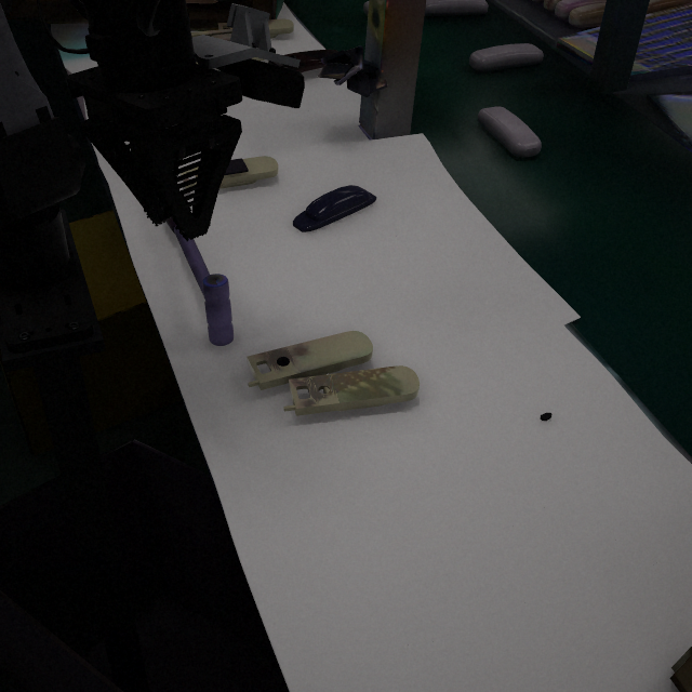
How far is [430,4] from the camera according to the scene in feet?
4.324

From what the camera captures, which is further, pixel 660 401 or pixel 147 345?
pixel 147 345

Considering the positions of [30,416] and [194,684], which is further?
[30,416]

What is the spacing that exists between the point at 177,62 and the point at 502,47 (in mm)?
768

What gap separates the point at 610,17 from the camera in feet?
3.615

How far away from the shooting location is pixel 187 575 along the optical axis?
136.9cm

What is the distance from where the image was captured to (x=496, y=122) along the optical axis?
3.422ft

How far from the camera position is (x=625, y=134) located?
1075 mm

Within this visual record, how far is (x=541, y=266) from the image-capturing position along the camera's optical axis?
86.9cm

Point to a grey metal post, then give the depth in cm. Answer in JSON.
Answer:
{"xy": [399, 58], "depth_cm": 98.4}

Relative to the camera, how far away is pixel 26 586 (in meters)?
1.195

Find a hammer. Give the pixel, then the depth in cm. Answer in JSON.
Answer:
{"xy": [217, 315], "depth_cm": 73.9}

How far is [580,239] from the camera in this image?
0.906 m

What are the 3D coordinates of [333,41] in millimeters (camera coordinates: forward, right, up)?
(1256, -17, 414)

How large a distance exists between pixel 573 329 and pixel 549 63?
22.20 inches

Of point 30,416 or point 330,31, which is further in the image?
point 30,416

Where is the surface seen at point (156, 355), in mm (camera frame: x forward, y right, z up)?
(1697, -349, -17)

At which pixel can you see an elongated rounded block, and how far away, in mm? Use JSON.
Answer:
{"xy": [505, 133], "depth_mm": 1028}

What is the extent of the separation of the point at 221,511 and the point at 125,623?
0.178m

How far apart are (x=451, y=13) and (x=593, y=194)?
0.490 meters
